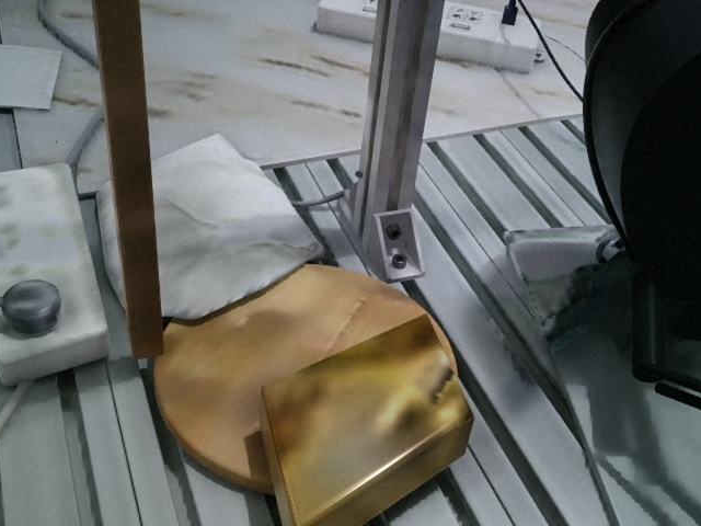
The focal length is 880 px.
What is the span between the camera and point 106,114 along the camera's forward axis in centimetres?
39.7

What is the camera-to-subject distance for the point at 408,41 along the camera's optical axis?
0.510 meters

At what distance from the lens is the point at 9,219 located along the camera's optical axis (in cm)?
56.1

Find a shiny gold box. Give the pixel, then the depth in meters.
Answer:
[355, 399], 0.440 meters

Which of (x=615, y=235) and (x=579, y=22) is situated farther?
(x=579, y=22)

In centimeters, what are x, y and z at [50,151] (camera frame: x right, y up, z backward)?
(-22.5, 8.4, -66.2)

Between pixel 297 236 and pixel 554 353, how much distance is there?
187mm

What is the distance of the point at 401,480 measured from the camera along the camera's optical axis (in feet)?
1.394

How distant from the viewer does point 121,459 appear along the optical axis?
46.0cm

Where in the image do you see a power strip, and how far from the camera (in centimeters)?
[34, 311], 48.1 centimeters

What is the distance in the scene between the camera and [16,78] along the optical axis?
0.733 meters

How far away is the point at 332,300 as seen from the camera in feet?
1.802

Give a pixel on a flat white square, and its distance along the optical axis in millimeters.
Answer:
[2,77], 733 millimeters

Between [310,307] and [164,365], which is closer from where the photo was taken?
[164,365]

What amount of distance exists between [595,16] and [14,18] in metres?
0.568

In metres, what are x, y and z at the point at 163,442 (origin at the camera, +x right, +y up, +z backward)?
(-0.104, -0.099, -0.487)

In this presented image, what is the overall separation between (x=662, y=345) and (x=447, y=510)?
0.142 m

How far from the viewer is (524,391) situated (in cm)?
52.2

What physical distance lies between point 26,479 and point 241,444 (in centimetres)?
10.9

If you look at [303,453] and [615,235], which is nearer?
[303,453]
